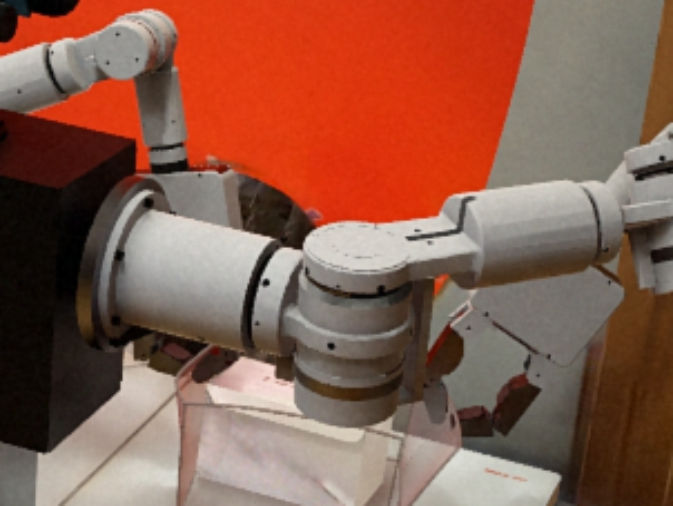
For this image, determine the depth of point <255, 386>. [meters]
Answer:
2.46 m
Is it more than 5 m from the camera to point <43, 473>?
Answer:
No
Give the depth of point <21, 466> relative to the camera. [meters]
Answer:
2.07 m
